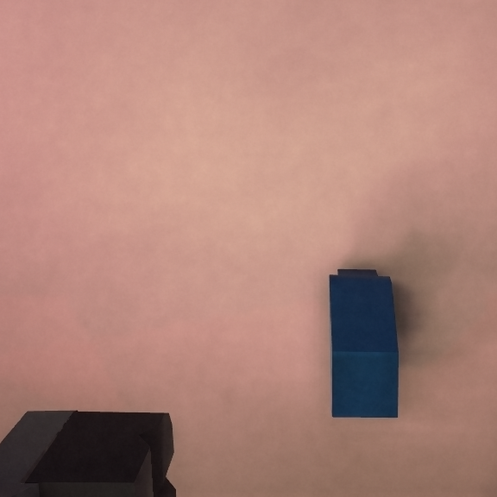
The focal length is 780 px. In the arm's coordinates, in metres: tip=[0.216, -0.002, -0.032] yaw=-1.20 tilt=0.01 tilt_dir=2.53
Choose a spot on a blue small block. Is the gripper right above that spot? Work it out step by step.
Blue small block: pixel (355, 335)
Spot straight below the gripper: (335, 396)
Error right in the picture ≈ 0.003 m
Error up in the picture ≈ 0.008 m
Picture right, in the arm's axes = (cos(yaw), sin(yaw)) = (cos(-1.20), sin(-1.20)) = (0.362, -0.932)
Picture up, in the arm's axes = (-sin(yaw), cos(yaw)) = (0.932, 0.362)
Move = error right * picture right + error up * picture up = 0.003 * (0.362, -0.932) + 0.008 * (0.932, 0.362) = (0.009, 0.000) m
Target = tip + move = (0.216, -0.002) + (0.009, 0.000) = (0.225, -0.002) m
Distance to move = sqrt(0.009^2 + 0.000^2) = 0.009 m
Lined up (within 0.02 m)? 0.009 < 0.02, so yes
